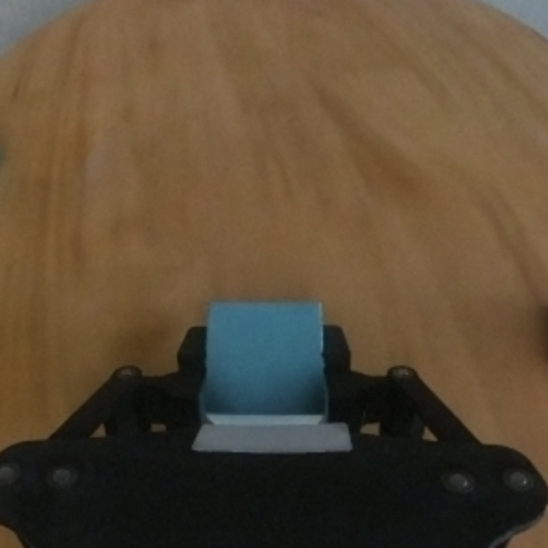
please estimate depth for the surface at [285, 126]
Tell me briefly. 20.4 centimeters, roughly.
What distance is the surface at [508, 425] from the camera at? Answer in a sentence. It's roughly 13.4 centimeters from the lens.
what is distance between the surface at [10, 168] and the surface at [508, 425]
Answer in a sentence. That's roughly 27.2 centimeters.
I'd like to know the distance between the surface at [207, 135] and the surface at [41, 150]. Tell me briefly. Just about 9.6 centimeters.
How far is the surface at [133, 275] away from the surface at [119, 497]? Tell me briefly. Somewhere around 12.1 centimeters.
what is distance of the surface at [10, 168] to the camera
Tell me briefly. Roughly 18.9 centimeters.
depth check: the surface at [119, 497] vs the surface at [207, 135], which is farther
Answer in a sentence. The surface at [207, 135] is the more distant one.
